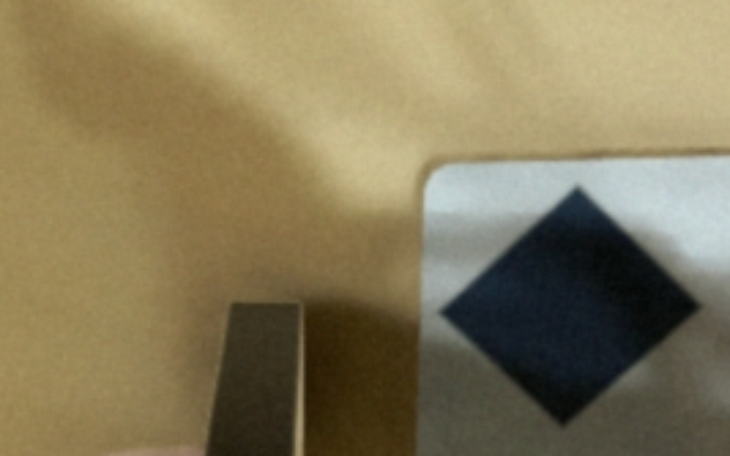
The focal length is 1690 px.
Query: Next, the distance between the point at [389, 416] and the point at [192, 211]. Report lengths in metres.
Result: Around 0.029 m
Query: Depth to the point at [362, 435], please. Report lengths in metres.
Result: Around 0.173 m
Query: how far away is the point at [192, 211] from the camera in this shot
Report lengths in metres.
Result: Around 0.164 m
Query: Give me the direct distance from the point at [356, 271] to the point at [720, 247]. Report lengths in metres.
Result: Around 0.035 m
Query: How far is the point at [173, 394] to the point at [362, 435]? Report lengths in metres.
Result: Around 0.020 m
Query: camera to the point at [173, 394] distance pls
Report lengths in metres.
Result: Around 0.171 m
